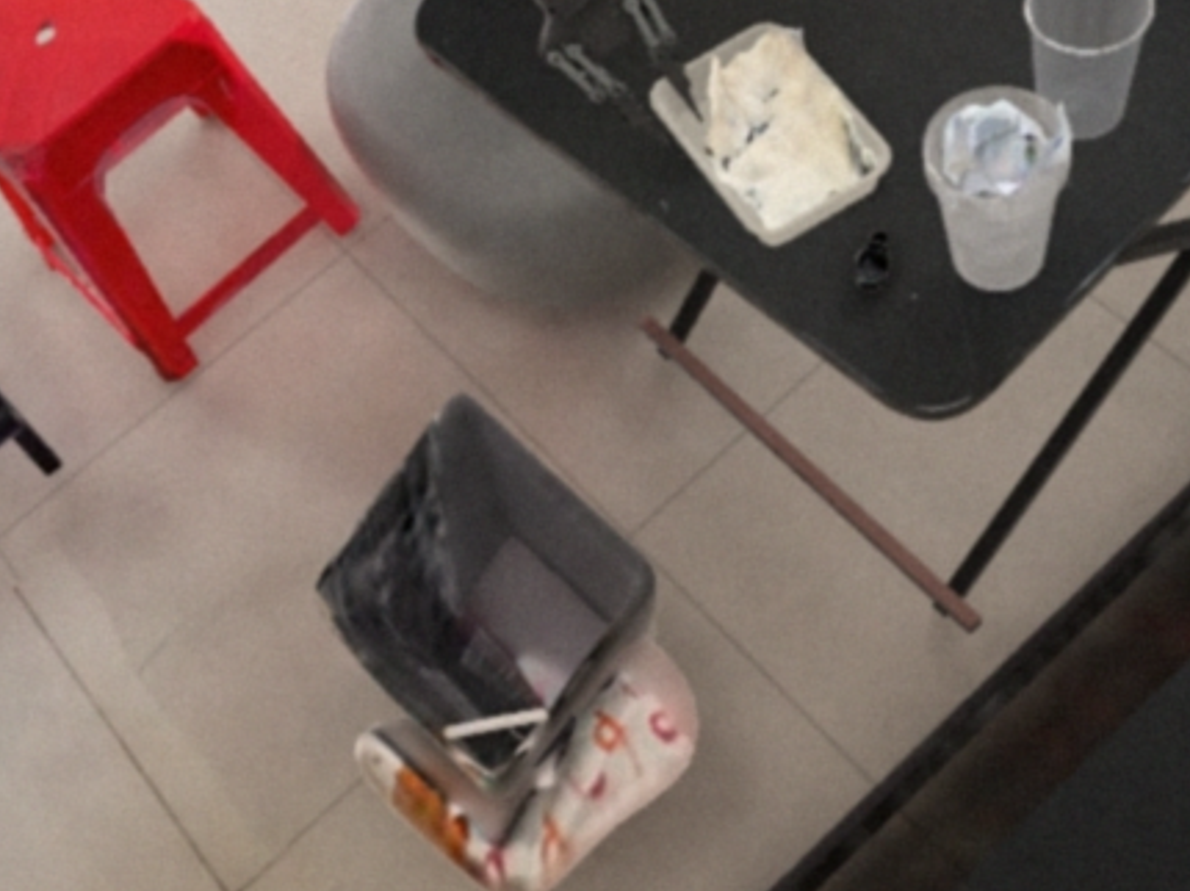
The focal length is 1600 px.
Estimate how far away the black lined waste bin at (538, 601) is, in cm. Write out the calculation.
Real span ≈ 41.5 cm
Edge pixels: (351, 529), (647, 802)
Span in the image = √((647 − 351)² + (802 − 529)²) = 403 px
Depth = focal length × real span ÷ span in the image = 1600 × 41.5 ÷ 403 = 164.8 cm
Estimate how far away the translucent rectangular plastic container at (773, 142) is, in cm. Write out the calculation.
Real span ≈ 12.0 cm
Edge pixels: (708, 177), (833, 85)
Span in the image = √((833 − 708)² + (177 − 85)²) = 155 px
Depth = focal length × real span ÷ span in the image = 1600 × 12.0 ÷ 155 = 123.9 cm
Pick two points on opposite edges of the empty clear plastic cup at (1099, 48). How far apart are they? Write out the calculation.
Real span ≈ 6.9 cm
Edge pixels: (1032, 48), (1139, 48)
Span in the image = 1139 − 1032 = 107 px
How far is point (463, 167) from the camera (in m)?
1.907
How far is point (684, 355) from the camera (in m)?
1.920
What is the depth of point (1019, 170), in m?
1.034
